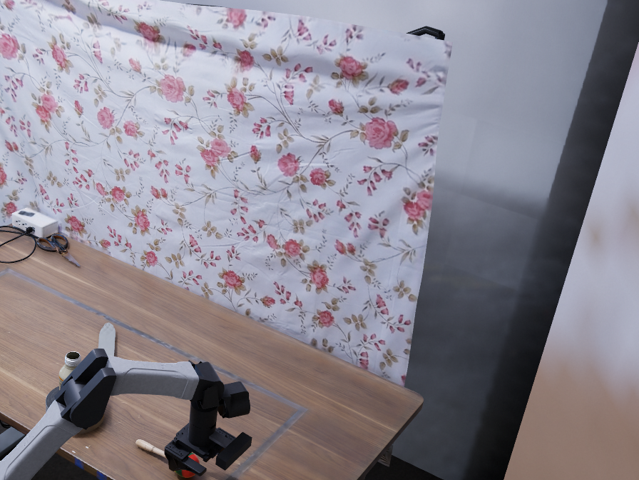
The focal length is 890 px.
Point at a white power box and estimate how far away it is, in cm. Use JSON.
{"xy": [46, 226], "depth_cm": 283.7}
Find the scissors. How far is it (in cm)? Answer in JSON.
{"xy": [60, 248], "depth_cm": 279.1}
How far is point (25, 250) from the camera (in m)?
2.780
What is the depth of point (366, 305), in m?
2.377
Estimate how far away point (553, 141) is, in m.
2.629
